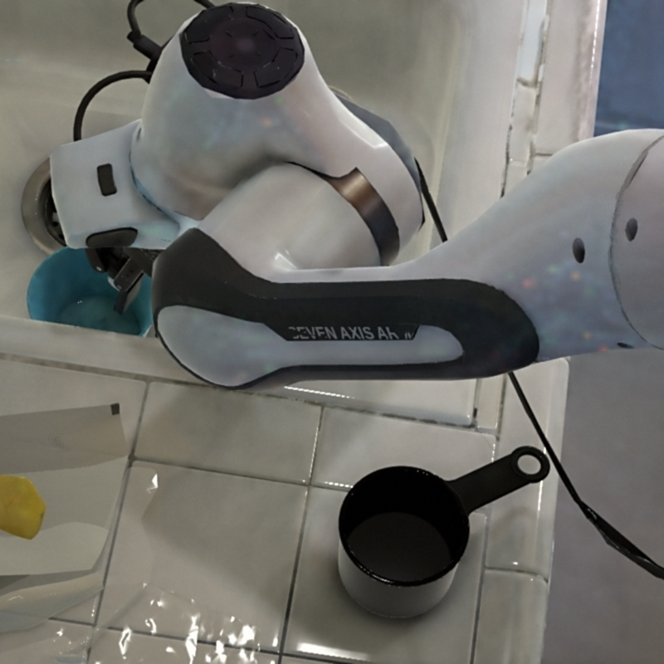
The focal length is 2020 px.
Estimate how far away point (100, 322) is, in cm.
151.8
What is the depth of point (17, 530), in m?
1.21
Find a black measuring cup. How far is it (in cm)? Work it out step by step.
Pixel: (426, 541)
Endpoints: (381, 468), (468, 542)
Apparent size = √((468 − 381)² + (542 − 468)²) = 114 px
Real size ≈ 6.8 cm
Distance = focal length × real size / apparent size = 2020 × 6.8 / 114 = 120.5 cm
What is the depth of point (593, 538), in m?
2.25
